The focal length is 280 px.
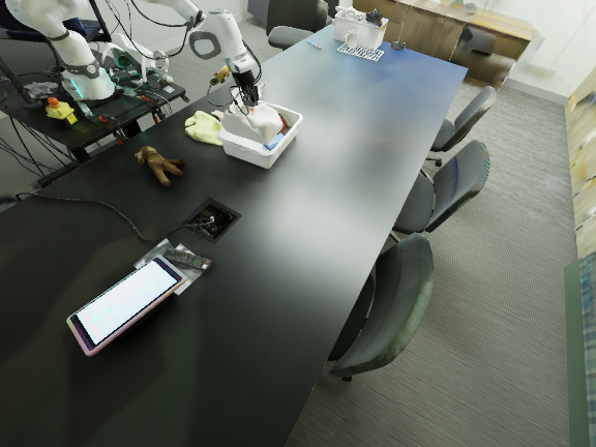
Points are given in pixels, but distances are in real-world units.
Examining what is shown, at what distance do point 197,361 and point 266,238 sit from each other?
44.1 cm

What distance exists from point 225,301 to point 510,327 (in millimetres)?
1718

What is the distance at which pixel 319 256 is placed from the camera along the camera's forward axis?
1012 mm

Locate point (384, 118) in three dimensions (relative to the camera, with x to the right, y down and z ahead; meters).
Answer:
(0.510, -0.608, 1.570)

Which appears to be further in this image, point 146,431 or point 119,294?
point 119,294

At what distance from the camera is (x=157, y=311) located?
885 millimetres

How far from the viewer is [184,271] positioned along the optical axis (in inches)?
37.96

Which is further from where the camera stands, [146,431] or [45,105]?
[45,105]

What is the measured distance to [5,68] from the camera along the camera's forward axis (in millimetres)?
1239

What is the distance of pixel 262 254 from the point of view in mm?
1012

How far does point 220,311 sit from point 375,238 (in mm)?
604

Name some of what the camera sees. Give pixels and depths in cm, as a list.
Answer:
- white plastic bag (239, 124): 113.1 cm
- dark grey bar (205, 265): 96.1 cm
- white tub (371, 33): 201.2 cm
- tablet (96, 319): 81.4 cm
- emergency stop switch (62, 110): 125.7 cm

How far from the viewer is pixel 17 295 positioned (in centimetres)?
91.1

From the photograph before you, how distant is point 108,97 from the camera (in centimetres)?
138.0

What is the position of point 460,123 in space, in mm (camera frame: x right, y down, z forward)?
(1239, -754, 1986)

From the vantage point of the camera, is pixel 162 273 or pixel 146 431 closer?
pixel 146 431

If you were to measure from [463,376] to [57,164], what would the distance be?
3074mm

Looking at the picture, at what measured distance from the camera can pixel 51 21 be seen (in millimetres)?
1104
